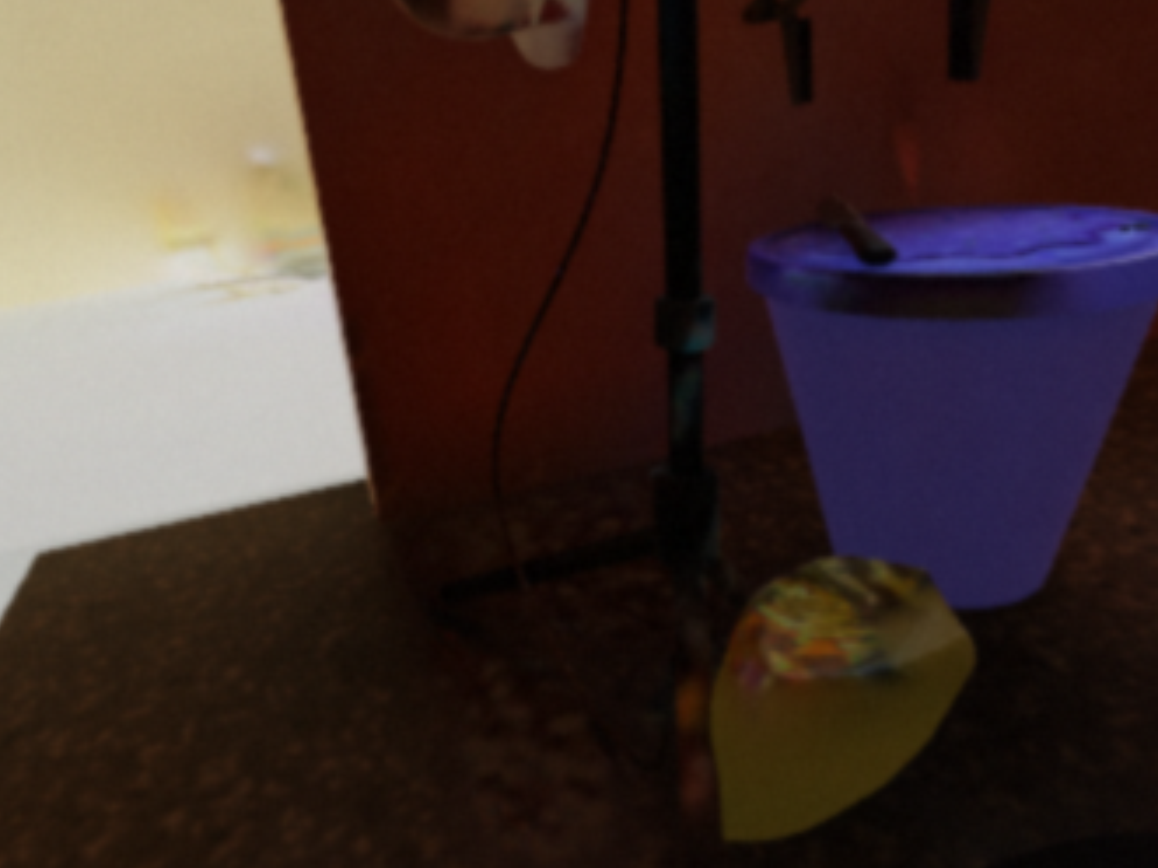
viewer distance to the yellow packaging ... 11.4in.
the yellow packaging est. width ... 4.4in.
